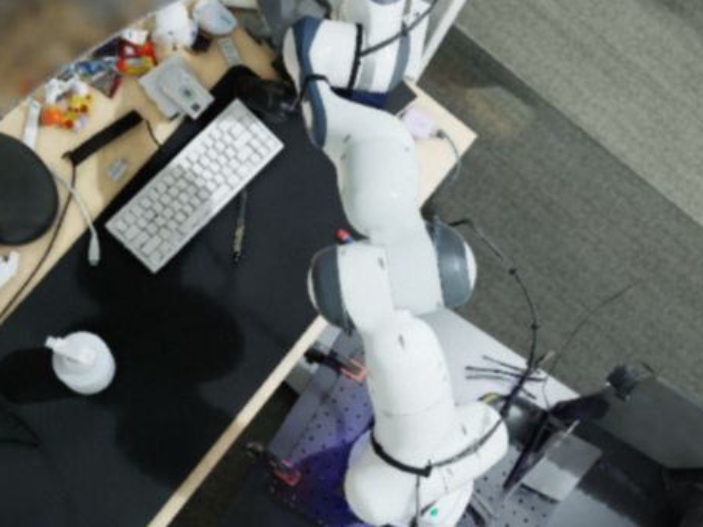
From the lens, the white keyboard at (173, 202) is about 2.03 m away.
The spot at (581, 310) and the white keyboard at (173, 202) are 1.28 m apart.
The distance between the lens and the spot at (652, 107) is 3.06 m.
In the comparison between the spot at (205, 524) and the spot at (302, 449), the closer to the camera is the spot at (302, 449).
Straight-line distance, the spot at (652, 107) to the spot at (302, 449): 1.54 m.
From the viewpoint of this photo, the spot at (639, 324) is 2.95 m away.
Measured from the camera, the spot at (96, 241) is 2.03 m away.
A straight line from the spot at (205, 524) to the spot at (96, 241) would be 0.94 m long.
